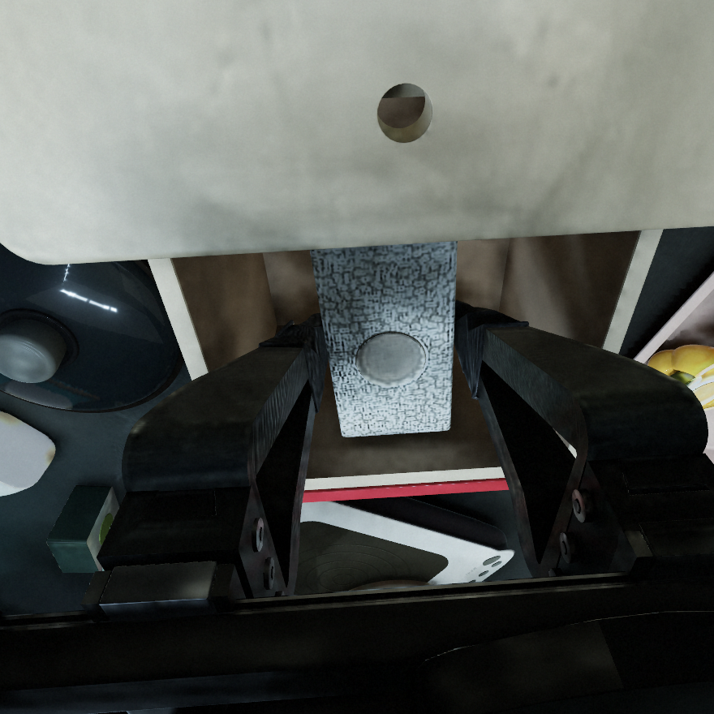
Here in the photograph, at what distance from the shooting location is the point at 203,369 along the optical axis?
0.396 ft

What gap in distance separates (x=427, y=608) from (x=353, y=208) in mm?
62

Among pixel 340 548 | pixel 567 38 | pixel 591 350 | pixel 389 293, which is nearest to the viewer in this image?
pixel 567 38

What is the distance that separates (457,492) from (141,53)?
0.455ft

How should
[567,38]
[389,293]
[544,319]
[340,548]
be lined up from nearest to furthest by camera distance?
[567,38] < [389,293] < [544,319] < [340,548]

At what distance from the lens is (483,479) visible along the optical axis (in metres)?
0.152

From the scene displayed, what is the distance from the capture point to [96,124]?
0.241ft

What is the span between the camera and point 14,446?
0.865 ft

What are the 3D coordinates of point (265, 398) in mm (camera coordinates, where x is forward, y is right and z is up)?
(86, -16, -7)

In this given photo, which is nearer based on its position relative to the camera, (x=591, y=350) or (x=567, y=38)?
(x=567, y=38)

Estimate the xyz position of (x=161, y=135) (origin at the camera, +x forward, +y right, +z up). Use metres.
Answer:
(0.074, -0.031, 0.035)

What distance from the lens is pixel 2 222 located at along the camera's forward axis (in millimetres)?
83

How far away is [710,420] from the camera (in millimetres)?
281

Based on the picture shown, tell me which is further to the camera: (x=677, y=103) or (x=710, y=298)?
(x=710, y=298)

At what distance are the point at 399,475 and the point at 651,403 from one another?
0.291 feet

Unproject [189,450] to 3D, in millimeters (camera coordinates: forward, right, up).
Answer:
(75, -26, -14)

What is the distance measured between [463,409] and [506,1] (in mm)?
127

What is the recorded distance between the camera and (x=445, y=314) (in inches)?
4.97

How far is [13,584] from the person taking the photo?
15.37 inches

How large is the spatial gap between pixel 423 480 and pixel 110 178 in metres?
0.118

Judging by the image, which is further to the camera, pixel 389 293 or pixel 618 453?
pixel 389 293

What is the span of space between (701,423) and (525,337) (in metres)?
0.041

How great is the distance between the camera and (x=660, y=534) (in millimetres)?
64
